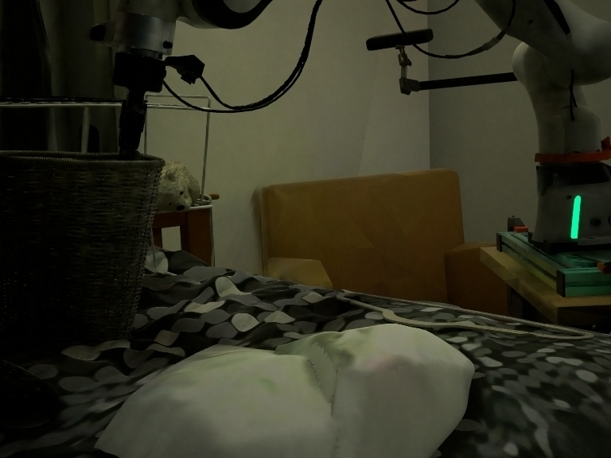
The grey wicker basket at (43, 190) has a depth from the camera of 1.08 metres.
From the lens, the white clothes hanger at (390, 313) is about 1.17 metres away.
When pixel (232, 130) and the white wire rack at (196, 203) are compared by camera distance, the farther is pixel (232, 130).
Between pixel (306, 363) and pixel (235, 204), the more distant from the lens is pixel (235, 204).
The camera depth at pixel (11, 329) is 1.14 metres.
In this image, the depth of pixel (533, 280) is roughly 1.42 metres.
